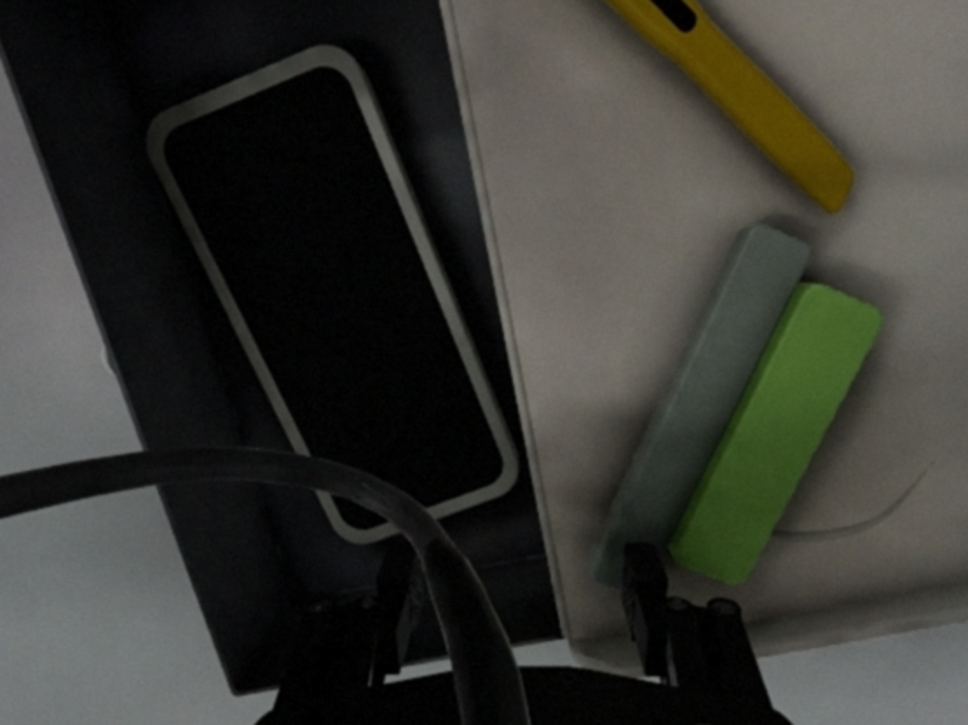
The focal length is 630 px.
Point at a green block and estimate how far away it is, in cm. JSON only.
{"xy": [736, 452], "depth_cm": 16.1}
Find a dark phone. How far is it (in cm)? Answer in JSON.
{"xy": [318, 147], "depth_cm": 20.5}
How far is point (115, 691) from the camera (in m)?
0.278
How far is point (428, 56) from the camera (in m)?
0.211
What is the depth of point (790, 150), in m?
0.150
